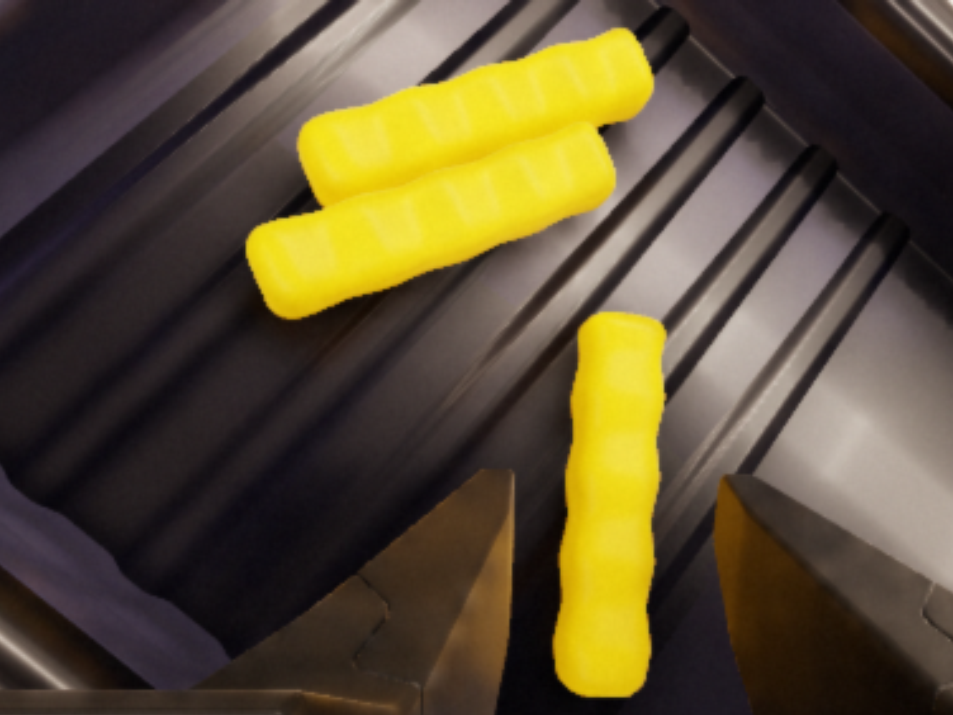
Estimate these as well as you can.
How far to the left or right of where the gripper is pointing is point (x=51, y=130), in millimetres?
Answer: Left by 75mm.
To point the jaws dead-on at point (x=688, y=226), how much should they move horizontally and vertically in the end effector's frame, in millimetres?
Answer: Right by 15mm, up by 29mm.
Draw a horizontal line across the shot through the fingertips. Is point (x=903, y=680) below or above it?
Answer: Below.
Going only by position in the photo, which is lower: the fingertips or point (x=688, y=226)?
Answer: The fingertips.
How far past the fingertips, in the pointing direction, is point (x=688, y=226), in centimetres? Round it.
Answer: 4cm.
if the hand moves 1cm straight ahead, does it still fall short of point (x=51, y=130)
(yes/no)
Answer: Yes.
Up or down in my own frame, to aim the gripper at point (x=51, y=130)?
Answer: Up.
